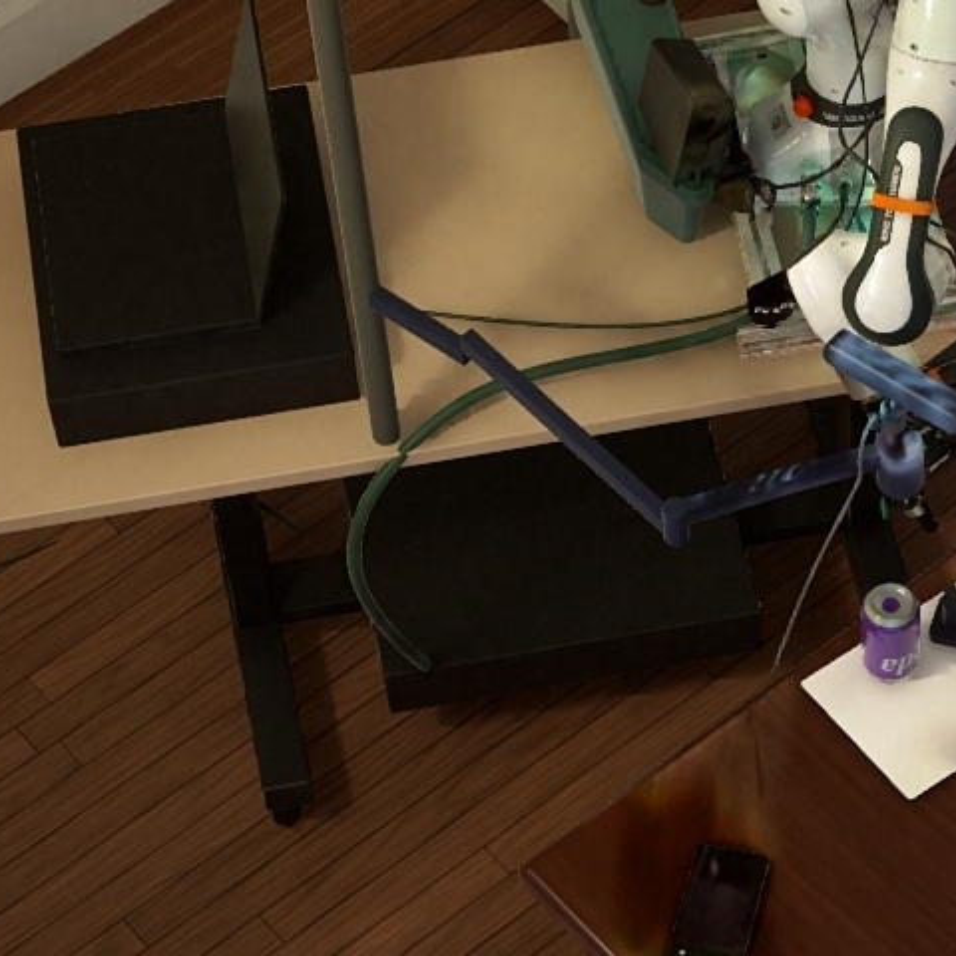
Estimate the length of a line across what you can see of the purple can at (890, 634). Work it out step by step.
Real size ~ 6.6 cm
Opposite edges: (860, 634), (920, 634)
Size in the image = 920 - 860 = 60 px
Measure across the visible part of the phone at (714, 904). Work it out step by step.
Real size ~ 8.1 cm
Opposite edges: (683, 896), (754, 914)
Size in the image = sqrt((754 - 683)**2 + (914 - 896)**2) = 73 px
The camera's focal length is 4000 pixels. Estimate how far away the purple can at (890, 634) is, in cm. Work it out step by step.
Depth = focal length * real size / size in the image = 4000 * 6.6 / 60 = 440.0 cm
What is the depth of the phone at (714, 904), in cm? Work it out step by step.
Depth = focal length * real size / size in the image = 4000 * 8.1 / 73 = 443.8 cm
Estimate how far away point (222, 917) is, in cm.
525.0
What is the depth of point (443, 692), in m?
5.24
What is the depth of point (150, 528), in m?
5.63
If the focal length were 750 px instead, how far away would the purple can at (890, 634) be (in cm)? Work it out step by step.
Depth = focal length * real size / size in the image = 750 * 6.6 / 60 = 82.5 cm
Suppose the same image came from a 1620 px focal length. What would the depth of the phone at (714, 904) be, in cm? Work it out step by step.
Depth = focal length * real size / size in the image = 1620 * 8.1 / 73 = 179.8 cm
